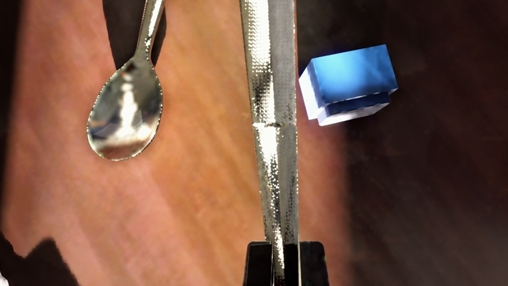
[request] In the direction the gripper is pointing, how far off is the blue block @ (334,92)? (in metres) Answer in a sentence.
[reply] Depth-wise, along the approach, the blue block @ (334,92) lies in front of the fingers by 0.073 metres.
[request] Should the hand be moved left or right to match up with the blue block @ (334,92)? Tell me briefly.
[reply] Measured against the claw, the blue block @ (334,92) lies right.
